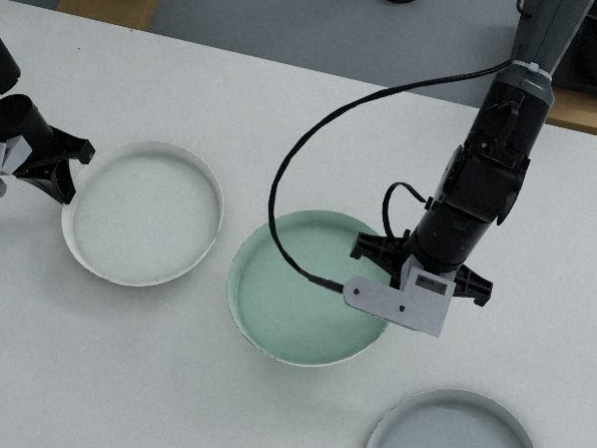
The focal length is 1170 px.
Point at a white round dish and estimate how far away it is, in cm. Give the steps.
Position in the image: (128, 212)
Edge pixels: (113, 282), (171, 143)
Span in pixels = sqrt((171 - 113)^2 + (282 - 143)^2) = 151 px
True span: about 18.0 cm
Depth = focal length * true span / span in pixels = 1170 * 18.0 / 151 = 139.5 cm
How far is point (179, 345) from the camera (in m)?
1.300
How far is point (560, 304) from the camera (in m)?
1.318
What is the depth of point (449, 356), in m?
1.293
